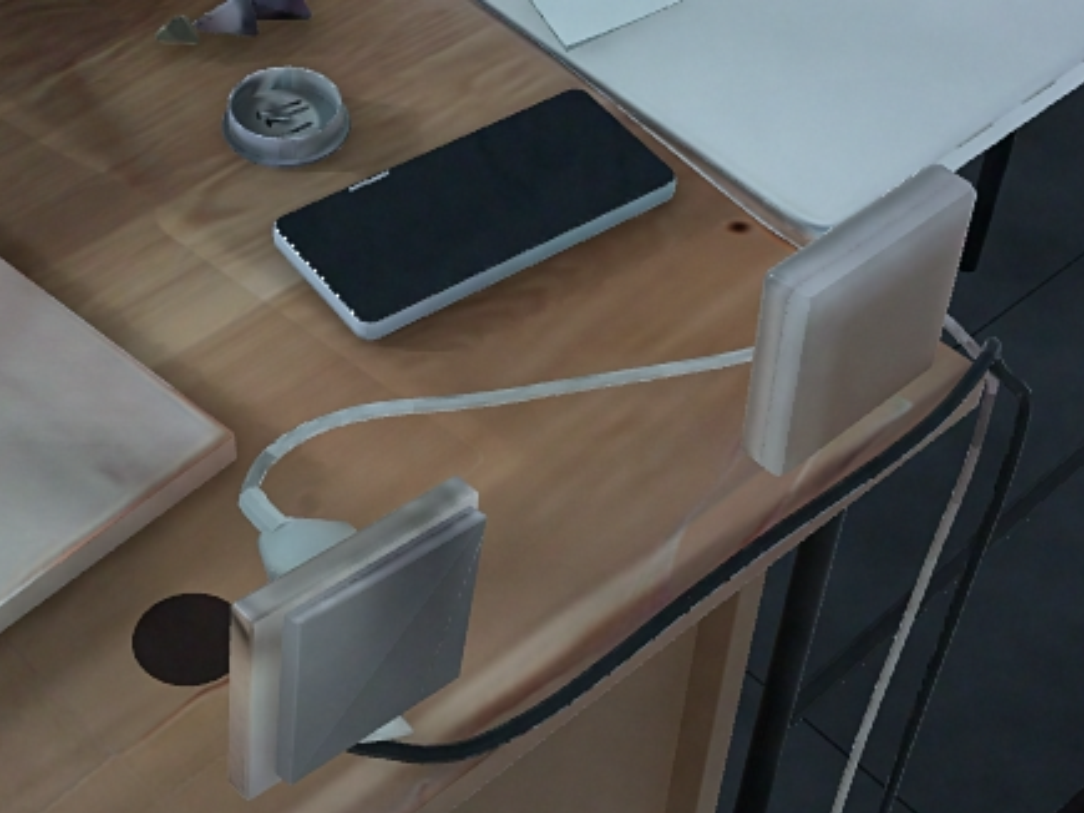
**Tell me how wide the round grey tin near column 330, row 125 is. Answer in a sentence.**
I'd say 0.057 meters.

